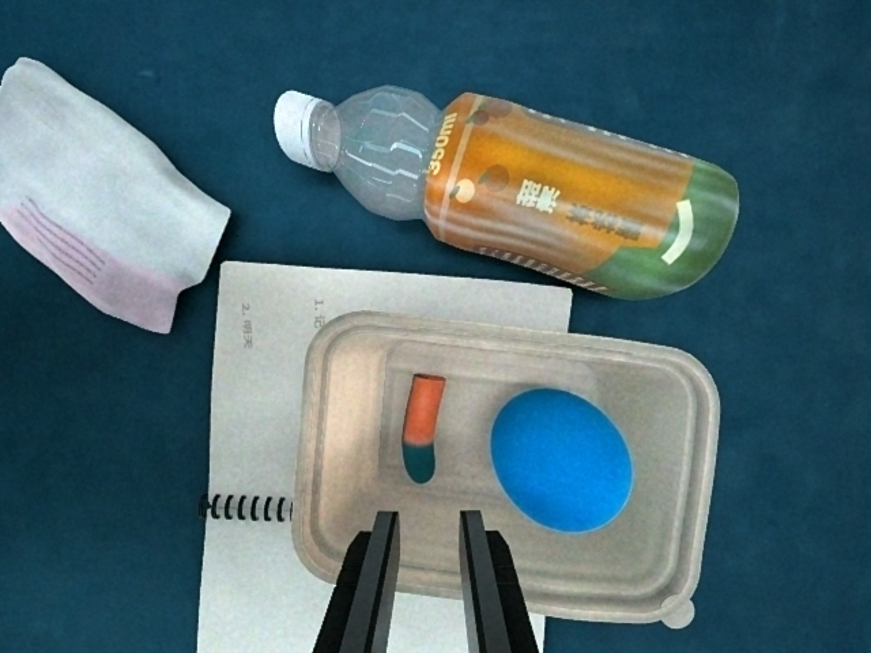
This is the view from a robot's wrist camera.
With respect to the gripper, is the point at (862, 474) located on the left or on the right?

right

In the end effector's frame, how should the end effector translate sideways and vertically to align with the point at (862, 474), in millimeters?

right: 275 millimeters; down: 40 millimeters

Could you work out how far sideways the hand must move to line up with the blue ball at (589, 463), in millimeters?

right: 63 millimeters

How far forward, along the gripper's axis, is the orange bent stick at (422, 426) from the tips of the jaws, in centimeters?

about 6.2 centimeters

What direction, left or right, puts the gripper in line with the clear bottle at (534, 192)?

right

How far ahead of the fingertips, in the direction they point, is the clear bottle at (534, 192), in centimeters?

about 4.9 centimeters

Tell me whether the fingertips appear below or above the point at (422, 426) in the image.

below

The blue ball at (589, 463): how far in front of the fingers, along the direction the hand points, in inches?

about 0.9 inches

